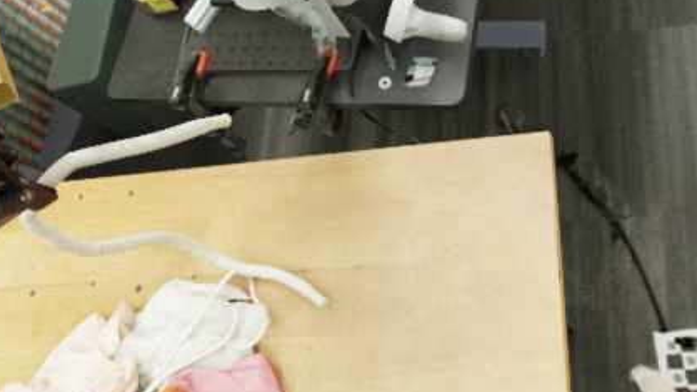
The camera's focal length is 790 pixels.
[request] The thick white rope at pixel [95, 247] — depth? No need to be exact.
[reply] 0.78 m
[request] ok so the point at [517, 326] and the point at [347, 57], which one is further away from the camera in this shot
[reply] the point at [347, 57]
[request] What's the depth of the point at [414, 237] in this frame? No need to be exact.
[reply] 0.91 m
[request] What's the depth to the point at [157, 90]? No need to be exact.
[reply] 1.28 m
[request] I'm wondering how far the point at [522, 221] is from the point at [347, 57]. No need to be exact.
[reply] 0.41 m
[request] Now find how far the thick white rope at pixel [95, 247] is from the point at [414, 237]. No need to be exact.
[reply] 0.33 m
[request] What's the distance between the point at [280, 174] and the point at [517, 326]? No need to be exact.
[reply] 0.35 m
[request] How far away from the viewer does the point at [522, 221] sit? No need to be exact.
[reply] 0.86 m
